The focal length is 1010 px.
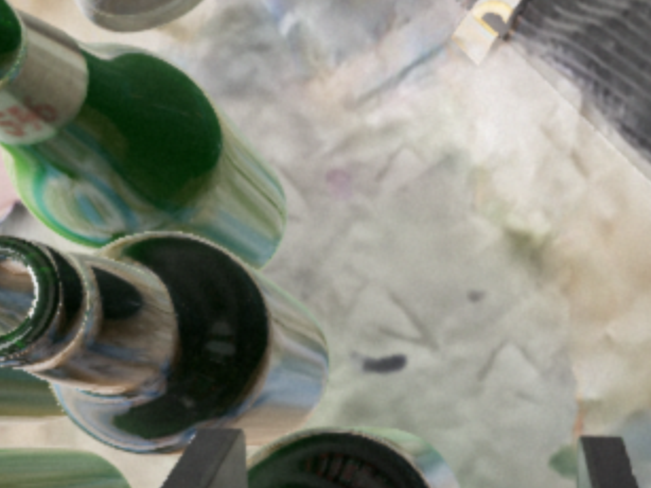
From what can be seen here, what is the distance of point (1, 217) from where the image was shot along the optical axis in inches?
19.61

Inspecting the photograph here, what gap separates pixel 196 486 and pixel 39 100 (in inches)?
5.98

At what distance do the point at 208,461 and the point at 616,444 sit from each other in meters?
0.060

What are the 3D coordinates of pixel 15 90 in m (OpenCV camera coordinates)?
(-0.074, -0.038, 0.257)

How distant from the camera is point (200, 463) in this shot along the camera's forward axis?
149mm

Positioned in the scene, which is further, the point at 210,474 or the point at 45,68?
the point at 45,68

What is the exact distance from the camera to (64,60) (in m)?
0.270

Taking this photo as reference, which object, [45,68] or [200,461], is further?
[45,68]

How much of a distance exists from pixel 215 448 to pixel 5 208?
14.69 inches

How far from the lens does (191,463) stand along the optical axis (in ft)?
0.489

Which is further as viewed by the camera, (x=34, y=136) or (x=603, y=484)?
(x=34, y=136)

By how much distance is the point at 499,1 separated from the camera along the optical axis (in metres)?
0.481

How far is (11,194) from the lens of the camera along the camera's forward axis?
0.500 m

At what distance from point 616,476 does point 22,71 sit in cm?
17.9

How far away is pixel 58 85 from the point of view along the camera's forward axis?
0.269m

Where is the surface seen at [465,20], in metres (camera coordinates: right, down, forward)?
(0.068, -0.108, 0.481)

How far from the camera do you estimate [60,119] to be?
0.276m
